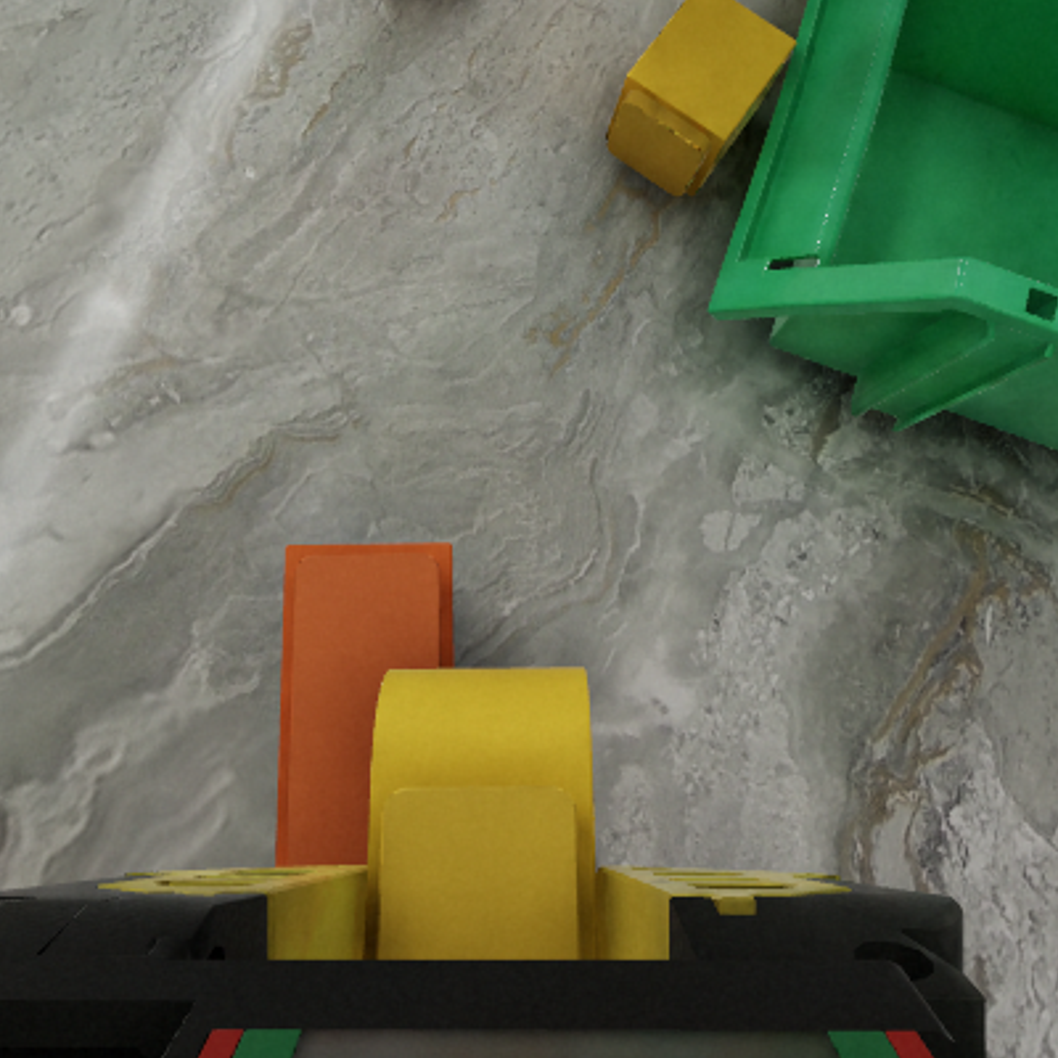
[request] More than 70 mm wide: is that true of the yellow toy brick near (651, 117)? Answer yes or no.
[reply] no
